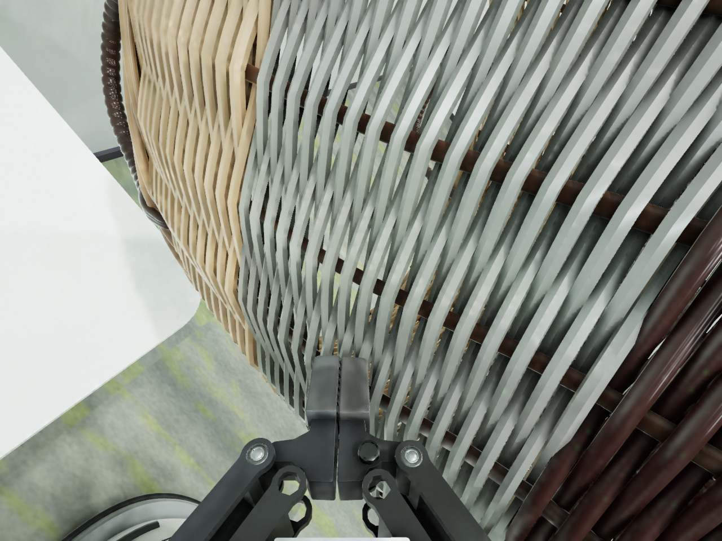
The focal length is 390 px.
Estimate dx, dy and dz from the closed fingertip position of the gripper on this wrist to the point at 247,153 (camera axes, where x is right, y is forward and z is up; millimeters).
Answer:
(-31, 9, 69)

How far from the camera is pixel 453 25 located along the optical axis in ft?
0.26

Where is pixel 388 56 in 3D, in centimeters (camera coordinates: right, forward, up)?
(0.6, 8.8, 4.9)

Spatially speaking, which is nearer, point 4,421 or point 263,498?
point 263,498

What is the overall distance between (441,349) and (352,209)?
0.137 feet

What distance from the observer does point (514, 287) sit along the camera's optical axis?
8.1 centimetres

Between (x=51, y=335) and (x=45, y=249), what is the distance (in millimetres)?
80

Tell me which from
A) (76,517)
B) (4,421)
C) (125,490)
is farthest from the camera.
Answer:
(125,490)

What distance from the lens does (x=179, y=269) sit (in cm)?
41.9

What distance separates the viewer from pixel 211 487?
858 mm

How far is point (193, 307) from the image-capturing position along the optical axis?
41.1 cm

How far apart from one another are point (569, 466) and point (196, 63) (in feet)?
0.52

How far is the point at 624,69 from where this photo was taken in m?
0.07

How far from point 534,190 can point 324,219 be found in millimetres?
54

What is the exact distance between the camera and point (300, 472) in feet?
0.28

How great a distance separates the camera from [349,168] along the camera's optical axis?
0.10 m

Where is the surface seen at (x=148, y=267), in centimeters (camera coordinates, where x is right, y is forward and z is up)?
(-21.9, 39.9, 0.3)

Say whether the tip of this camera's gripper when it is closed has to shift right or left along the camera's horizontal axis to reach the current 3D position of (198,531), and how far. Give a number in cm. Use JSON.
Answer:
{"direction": "left", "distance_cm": 2.7}

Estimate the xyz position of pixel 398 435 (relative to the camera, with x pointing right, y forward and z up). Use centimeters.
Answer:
(1.1, 11.7, -5.0)

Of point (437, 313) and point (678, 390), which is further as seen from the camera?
point (437, 313)

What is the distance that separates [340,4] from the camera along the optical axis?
94 millimetres

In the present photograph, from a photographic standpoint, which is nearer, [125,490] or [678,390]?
[678,390]

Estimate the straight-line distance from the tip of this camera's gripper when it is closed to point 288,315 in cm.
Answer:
2.7

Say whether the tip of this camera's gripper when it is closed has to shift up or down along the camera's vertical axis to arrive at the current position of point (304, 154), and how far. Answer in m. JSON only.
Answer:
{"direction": "up", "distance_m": 0.062}

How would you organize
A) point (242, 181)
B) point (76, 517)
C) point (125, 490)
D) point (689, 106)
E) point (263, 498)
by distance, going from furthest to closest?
1. point (125, 490)
2. point (76, 517)
3. point (242, 181)
4. point (263, 498)
5. point (689, 106)

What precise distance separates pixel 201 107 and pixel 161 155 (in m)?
0.05

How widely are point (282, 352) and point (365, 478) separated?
0.06 m
